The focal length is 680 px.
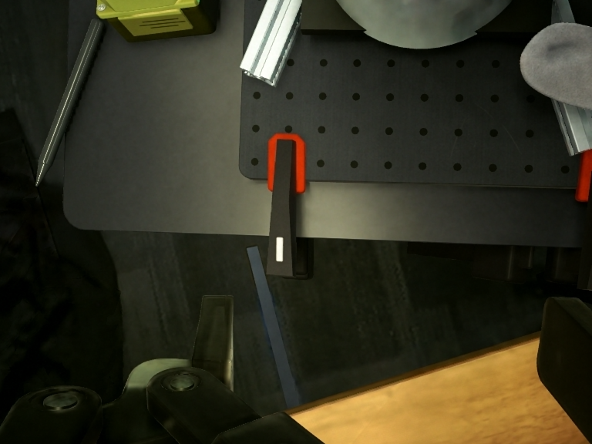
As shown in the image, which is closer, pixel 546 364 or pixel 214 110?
pixel 546 364

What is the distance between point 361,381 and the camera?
1.34m

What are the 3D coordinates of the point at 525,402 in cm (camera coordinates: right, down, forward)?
(15.2, 12.0, 44.7)

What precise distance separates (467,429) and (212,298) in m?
0.35

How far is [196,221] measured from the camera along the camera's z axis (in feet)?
1.76

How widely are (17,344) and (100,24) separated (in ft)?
3.23

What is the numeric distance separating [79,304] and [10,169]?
1.045 ft

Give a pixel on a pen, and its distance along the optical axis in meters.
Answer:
(92, 45), 0.543 meters

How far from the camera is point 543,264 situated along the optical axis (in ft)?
4.26

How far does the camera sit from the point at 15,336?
1335 millimetres

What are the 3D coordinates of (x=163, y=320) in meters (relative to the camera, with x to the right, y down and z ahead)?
(-0.272, 0.202, 1.391)

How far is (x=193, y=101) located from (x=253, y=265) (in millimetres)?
842

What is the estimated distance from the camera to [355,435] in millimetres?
460

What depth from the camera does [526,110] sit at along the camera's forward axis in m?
0.49

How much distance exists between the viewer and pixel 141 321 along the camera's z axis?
139.7 centimetres

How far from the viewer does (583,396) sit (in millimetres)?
143

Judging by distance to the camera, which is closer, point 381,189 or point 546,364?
point 546,364

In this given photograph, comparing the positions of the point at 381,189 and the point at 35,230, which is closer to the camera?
the point at 381,189
